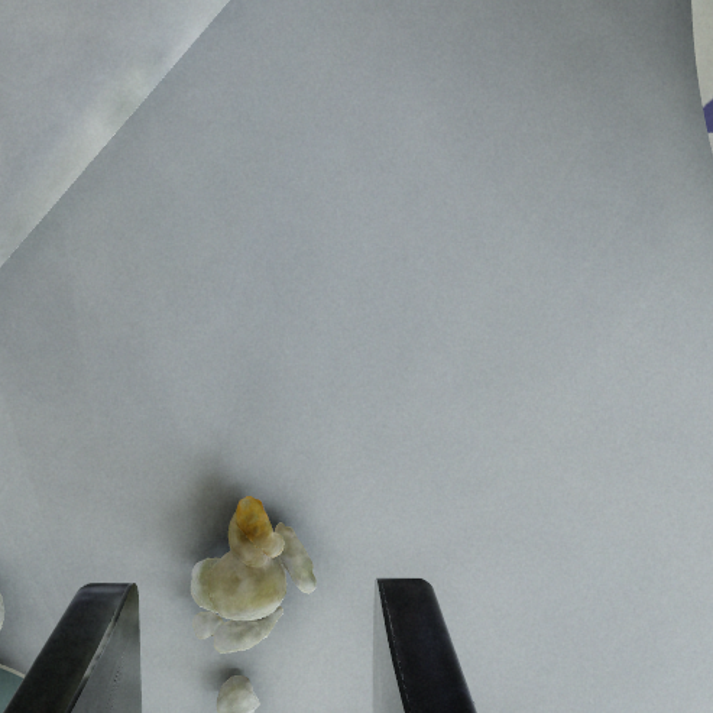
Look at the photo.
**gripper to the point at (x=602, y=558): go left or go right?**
right

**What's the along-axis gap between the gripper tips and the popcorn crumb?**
4.5 cm

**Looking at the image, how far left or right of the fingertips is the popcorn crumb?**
left 0.7 cm

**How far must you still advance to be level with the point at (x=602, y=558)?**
4.4 cm

